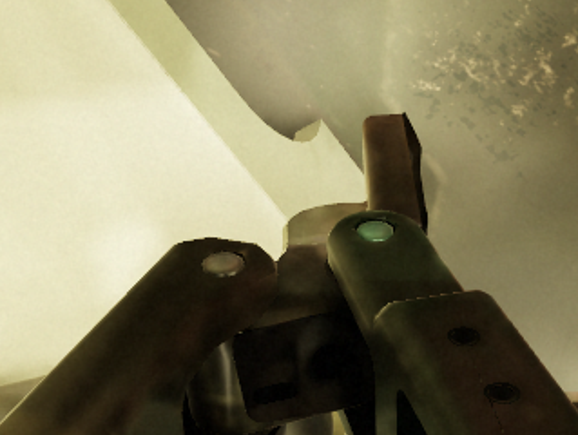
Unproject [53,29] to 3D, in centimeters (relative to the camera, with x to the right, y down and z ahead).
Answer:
(-6.3, -5.0, 28.4)

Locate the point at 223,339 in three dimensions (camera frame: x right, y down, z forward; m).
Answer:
(-0.007, 0.013, 0.116)

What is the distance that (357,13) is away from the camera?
0.372 meters

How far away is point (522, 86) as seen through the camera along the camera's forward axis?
388 mm

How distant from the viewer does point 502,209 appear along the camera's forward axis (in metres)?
0.421

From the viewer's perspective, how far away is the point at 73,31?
0.931ft

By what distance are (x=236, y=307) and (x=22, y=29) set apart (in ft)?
0.619

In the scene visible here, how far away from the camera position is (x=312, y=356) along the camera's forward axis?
0.126m

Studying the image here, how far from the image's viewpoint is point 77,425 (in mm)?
98

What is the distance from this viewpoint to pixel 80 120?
0.984ft

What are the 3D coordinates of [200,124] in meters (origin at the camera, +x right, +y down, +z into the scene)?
(-0.025, -0.026, 0.300)

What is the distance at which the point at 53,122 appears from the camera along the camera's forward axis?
30.1 centimetres

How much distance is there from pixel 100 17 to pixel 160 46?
0.067 ft

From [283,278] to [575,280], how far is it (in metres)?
0.335

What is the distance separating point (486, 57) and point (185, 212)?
13.3 centimetres

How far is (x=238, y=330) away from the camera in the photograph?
0.388 ft
